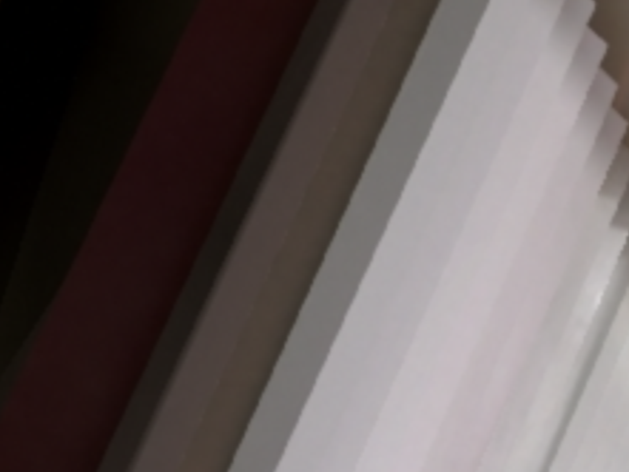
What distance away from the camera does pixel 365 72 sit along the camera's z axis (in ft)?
4.018

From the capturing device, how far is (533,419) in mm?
1699

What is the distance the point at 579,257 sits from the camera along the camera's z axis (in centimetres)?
166.9

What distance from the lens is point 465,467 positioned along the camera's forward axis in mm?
1577

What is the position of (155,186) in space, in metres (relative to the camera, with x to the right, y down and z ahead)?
(-0.063, -0.020, 1.034)

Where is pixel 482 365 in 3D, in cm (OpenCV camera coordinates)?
(9.9, 7.7, 153.5)

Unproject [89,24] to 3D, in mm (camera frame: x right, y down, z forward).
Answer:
(-99, -94, 1149)

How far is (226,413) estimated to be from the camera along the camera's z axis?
1.197m

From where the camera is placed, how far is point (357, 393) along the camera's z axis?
134.5 centimetres

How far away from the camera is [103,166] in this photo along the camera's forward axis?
3.685ft

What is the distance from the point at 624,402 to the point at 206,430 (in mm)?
806

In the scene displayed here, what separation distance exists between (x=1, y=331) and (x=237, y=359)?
12.8cm

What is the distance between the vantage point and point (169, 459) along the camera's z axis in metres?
1.106

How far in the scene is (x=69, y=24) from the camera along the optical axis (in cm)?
115.1
